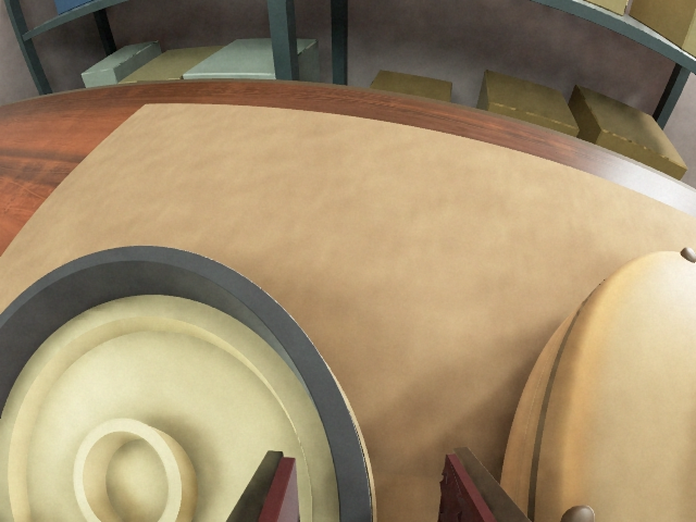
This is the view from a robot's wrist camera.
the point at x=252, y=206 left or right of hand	Left.
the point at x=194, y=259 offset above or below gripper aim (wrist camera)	Up 0.06 metres.
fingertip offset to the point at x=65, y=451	Left 0.11 metres, down 0.02 metres and forward 0.02 metres.
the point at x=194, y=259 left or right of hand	Left.
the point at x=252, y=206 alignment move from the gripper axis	Left 0.05 metres and up 0.09 metres.
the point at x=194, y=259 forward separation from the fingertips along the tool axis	0.03 metres.
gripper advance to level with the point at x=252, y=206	0.11 metres.
